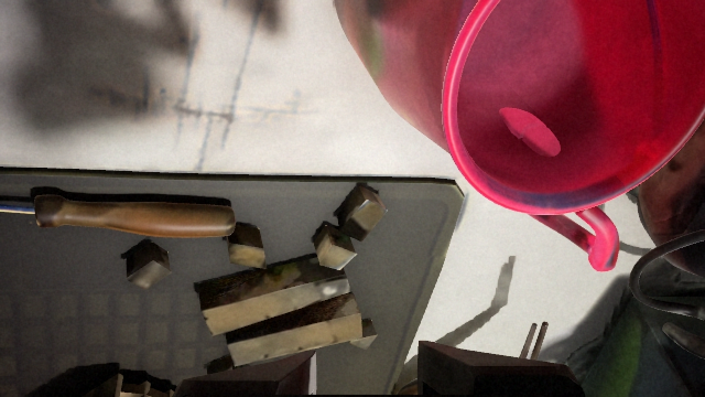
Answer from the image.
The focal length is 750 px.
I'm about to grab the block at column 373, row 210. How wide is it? To fit around the block at column 373, row 210, the fingers should spread 0.017 m.
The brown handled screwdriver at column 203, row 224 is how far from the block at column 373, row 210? The segment joining the block at column 373, row 210 and the brown handled screwdriver at column 203, row 224 has a length of 0.077 m.
